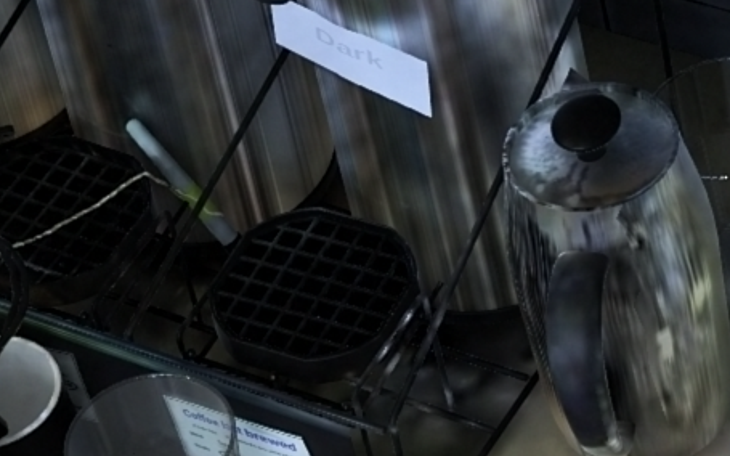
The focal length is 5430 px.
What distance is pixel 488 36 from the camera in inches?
113.87

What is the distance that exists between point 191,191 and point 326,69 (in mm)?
145

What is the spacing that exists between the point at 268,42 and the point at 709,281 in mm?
308

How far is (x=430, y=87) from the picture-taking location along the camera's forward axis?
290.9 cm

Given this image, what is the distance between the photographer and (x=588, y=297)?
2.813m

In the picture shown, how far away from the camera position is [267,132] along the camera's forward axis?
3.069m

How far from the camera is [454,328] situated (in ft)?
10.059

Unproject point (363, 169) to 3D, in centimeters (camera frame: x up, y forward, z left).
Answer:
(3.2, 298.7, 0.1)

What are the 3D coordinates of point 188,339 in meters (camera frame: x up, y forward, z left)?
(-0.063, 3.097, 0.100)

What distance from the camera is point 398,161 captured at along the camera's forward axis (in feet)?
9.709

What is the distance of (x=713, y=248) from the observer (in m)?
2.886

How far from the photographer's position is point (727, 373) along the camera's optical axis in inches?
116.18

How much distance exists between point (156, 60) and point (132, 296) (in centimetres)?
18.0

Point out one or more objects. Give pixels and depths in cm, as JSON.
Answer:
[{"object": "coffee pot", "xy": [576, 187], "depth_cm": 283.3}, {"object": "clear plastic container", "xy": [172, 440], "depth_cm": 295.0}]
